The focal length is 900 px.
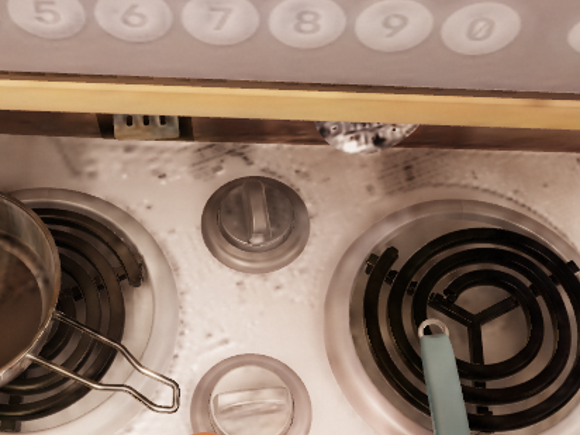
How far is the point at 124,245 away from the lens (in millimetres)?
414

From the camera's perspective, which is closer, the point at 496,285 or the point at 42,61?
the point at 42,61

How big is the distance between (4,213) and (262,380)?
0.449ft

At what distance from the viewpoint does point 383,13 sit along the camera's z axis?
6.54 inches

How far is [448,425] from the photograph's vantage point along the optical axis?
1.217ft

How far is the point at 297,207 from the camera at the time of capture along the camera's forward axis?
44.5 centimetres

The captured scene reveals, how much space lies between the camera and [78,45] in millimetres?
174

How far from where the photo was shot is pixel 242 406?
0.38 meters

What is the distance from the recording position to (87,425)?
1.240 feet

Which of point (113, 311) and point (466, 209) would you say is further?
point (466, 209)

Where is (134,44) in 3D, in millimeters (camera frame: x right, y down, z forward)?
(-30, -33, 173)

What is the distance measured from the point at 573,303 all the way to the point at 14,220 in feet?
0.84

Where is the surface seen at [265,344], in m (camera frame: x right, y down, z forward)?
(-0.011, 0.058, 0.414)

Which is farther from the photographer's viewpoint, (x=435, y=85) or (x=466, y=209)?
(x=466, y=209)

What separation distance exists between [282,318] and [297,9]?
0.884ft

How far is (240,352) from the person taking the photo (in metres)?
0.41

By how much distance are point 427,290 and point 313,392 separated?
6.9 cm
